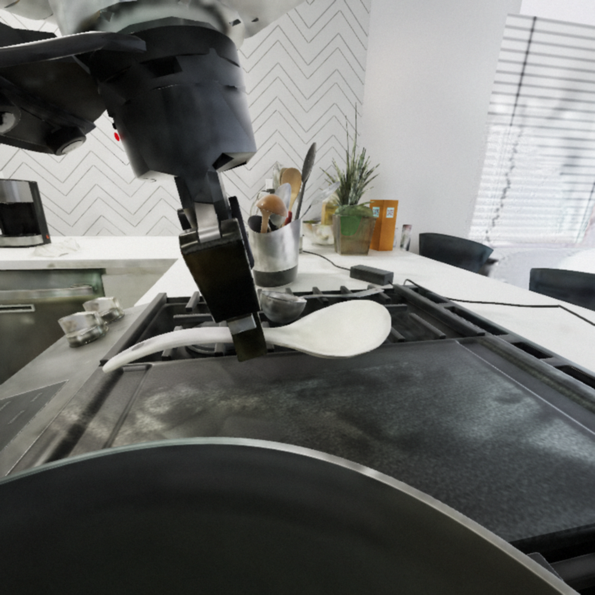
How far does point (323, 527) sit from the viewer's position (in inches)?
2.92

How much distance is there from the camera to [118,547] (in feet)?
0.25

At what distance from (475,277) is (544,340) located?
1.410 feet

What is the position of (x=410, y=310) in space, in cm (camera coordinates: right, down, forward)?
(22.3, 2.5, 58.8)

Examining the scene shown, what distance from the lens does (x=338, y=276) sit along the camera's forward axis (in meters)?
0.85

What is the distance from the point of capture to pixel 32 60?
9.0 centimetres

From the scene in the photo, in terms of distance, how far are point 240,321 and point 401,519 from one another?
13.7 cm

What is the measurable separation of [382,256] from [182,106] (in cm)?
109.6

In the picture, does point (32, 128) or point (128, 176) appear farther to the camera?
point (128, 176)

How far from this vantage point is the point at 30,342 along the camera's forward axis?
3.500 ft

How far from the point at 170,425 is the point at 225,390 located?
58 mm

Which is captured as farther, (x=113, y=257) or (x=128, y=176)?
(x=128, y=176)

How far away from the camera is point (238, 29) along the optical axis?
0.501 feet

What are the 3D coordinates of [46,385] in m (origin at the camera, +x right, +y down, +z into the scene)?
(-0.284, 0.099, 0.336)

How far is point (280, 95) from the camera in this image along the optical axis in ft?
4.90

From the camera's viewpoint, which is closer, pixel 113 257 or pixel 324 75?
pixel 113 257

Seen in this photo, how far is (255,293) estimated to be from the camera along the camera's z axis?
0.519 feet
